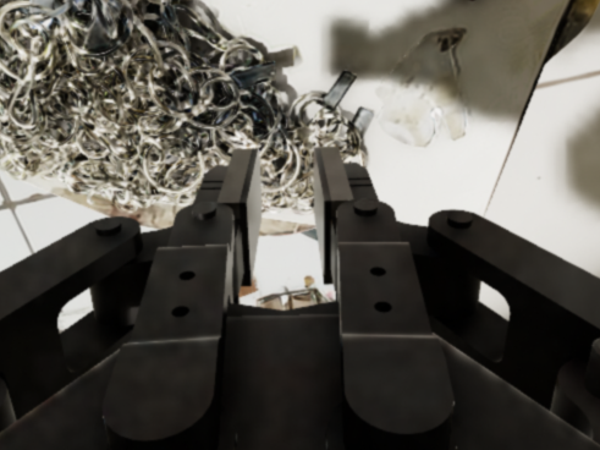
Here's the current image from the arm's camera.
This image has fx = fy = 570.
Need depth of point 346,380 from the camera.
about 6.6 cm
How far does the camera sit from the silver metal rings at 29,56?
about 21.8 cm
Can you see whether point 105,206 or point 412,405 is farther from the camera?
point 105,206
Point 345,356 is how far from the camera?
about 6.9 cm
